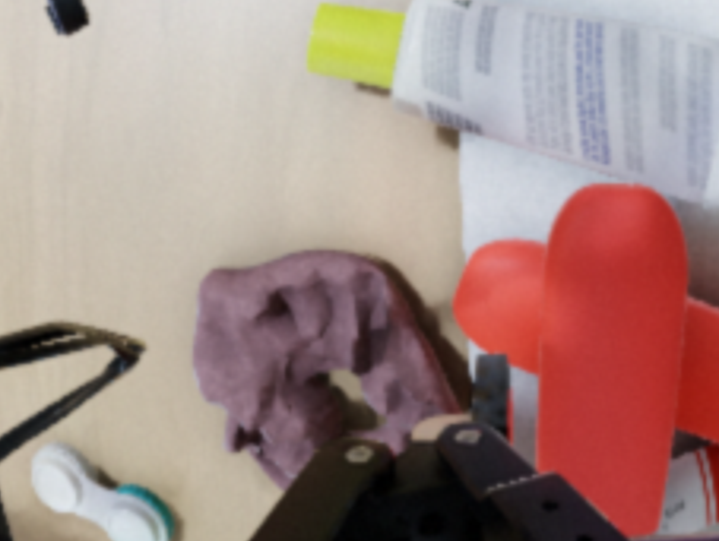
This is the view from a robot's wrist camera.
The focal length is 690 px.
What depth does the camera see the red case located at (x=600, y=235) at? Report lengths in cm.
The depth is 16.2cm.
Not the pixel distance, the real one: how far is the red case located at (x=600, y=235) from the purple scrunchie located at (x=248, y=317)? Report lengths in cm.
About 10.8cm.
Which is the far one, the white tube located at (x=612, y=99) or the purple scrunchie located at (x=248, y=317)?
The purple scrunchie is deeper.
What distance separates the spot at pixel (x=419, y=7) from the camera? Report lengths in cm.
Somewhere near 17.2cm.
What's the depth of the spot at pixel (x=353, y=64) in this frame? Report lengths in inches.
The depth is 7.1in.
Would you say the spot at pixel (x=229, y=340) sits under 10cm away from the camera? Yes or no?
no
